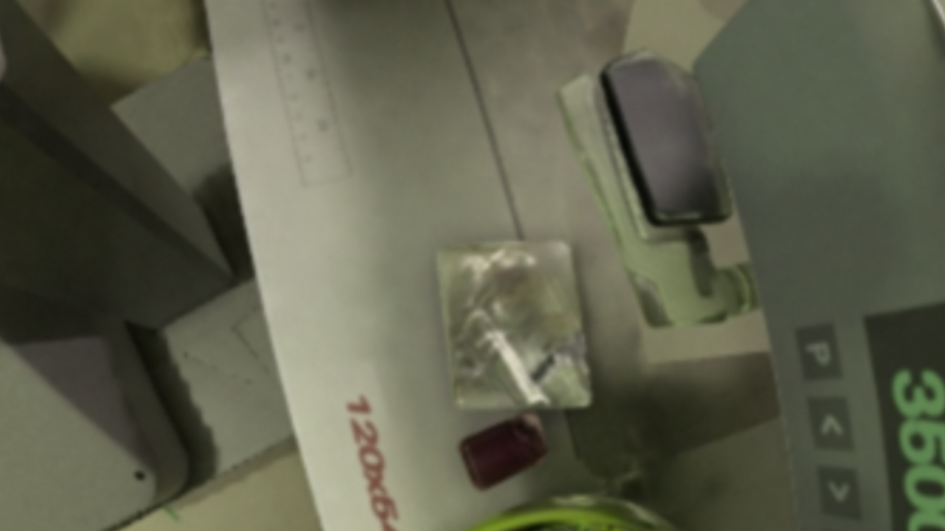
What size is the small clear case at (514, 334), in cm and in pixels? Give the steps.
Actual size ≈ 6.5 cm
Opposite edges: (503, 241), (523, 408)
Apparent size = √((523 − 503)² + (408 − 241)²) = 168 px
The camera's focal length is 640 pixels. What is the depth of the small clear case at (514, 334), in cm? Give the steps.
Distance = focal length × actual size / apparent size = 640 × 6.5 / 168 = 24.8 cm
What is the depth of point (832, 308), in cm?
11.8
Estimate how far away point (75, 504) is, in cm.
57.2
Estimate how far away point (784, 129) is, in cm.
12.0
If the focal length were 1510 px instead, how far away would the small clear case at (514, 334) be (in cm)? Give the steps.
Distance = focal length × actual size / apparent size = 1510 × 6.5 / 168 = 58.4 cm
